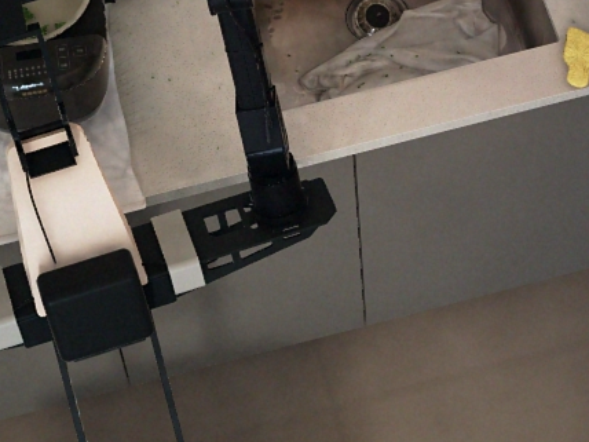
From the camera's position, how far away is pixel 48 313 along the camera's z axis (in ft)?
12.14

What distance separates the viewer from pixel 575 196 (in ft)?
14.41

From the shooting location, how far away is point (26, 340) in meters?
3.81

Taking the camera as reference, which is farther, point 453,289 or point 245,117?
point 453,289

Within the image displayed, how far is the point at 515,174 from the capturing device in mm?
4263

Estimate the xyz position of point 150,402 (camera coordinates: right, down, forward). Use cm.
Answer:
(-28.2, 35.6, 468.5)

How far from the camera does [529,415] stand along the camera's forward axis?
4.63 meters

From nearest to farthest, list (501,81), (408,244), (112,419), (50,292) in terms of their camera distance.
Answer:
(50,292) < (501,81) < (408,244) < (112,419)

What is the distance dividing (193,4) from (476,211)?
0.65m

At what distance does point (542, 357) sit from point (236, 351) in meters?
0.61

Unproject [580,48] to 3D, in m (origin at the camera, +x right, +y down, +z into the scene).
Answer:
(0.479, -0.288, 4.023)

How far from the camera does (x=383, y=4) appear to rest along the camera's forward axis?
14.325 ft

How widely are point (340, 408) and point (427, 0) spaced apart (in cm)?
83.2

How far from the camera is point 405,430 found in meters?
4.63

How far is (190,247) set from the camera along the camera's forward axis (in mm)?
3819

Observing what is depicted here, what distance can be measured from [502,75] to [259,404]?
97.5 centimetres

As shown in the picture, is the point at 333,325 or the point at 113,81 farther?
the point at 333,325
